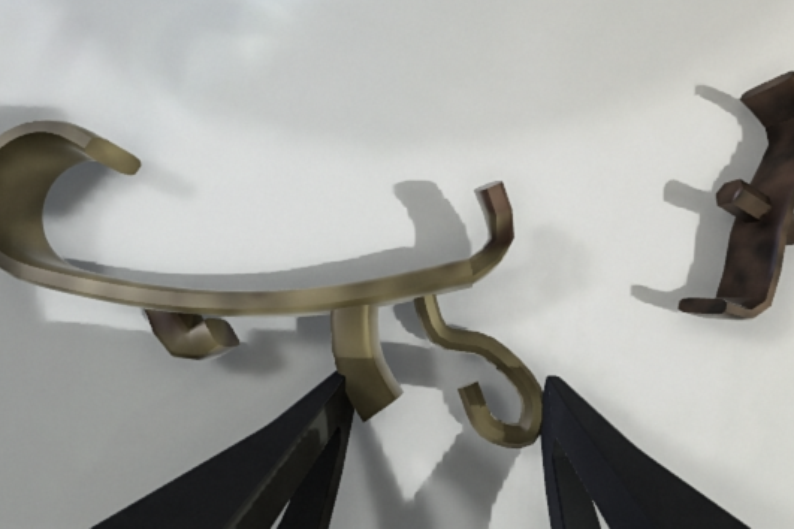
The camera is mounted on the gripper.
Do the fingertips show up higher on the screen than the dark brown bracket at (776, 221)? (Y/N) N.
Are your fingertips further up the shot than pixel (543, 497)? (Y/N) Y.
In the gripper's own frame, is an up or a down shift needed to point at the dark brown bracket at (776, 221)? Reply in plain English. To aim directly at the dark brown bracket at (776, 221), the end effector must shift, in its own frame, up.
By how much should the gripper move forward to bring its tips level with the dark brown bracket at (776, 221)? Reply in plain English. For the fingertips to be even with the dark brown bracket at (776, 221), the arm must advance 0.021m.
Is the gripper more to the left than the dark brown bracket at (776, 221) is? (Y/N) Y
